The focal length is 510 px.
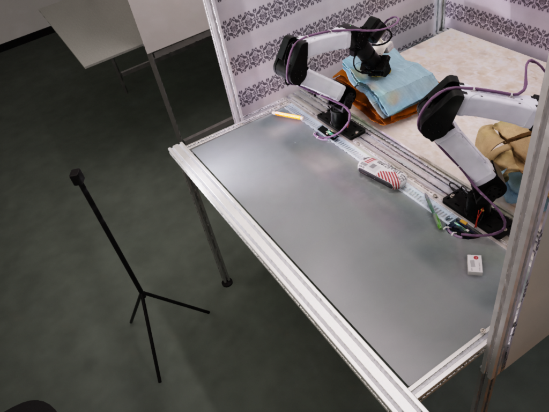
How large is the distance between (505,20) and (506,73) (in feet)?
0.839

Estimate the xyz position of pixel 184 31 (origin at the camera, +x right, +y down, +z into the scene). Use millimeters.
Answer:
(-471, -915, 2651)

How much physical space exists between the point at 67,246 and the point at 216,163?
142.0cm

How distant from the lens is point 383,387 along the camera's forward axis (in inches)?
42.24

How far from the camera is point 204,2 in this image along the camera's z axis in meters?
1.630

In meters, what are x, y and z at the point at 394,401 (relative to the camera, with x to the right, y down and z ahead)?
(0.249, 0.404, 1.049)

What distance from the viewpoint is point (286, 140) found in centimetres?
178.3

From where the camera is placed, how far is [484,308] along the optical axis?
1.170m

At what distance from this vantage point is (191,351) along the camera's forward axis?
214.4 centimetres

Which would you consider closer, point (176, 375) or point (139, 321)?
point (176, 375)

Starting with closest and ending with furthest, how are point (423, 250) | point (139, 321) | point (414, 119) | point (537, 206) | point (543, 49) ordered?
point (537, 206)
point (423, 250)
point (414, 119)
point (543, 49)
point (139, 321)

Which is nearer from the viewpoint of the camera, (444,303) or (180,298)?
(444,303)

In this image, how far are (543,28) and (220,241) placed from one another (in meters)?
1.683

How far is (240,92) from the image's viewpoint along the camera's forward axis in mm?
1890

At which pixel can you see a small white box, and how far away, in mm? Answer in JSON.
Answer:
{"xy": [475, 265], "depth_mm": 1245}

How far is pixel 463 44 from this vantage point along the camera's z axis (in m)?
2.071

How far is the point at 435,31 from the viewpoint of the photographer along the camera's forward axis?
7.378 feet

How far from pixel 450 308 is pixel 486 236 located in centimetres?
23.8
